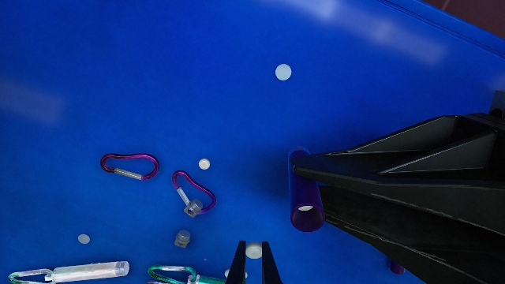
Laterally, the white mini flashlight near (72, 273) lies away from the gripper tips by 16.2 centimeters left.
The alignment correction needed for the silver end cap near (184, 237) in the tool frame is 6.0 centimeters left and 5.1 centimeters down.
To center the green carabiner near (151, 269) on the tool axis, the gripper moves 9.5 centimeters left and 9.1 centimeters down.
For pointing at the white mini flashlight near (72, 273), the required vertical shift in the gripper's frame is down.
